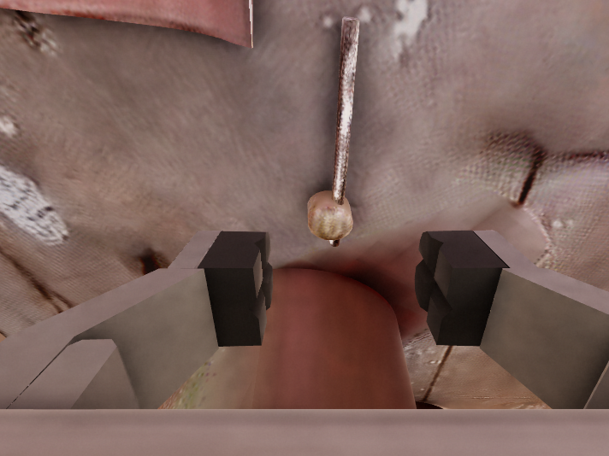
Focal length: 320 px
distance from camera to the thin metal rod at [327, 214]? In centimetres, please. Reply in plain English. It's roughly 11.4 cm from the lens.
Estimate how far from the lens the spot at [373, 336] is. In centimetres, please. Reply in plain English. Its depth is about 14.2 cm.
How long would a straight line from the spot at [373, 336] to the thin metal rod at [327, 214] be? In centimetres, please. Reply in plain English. 6.5 cm
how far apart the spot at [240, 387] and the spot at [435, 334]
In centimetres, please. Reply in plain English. Around 8.4 cm.
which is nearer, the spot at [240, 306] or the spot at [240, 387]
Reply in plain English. The spot at [240, 306] is in front.
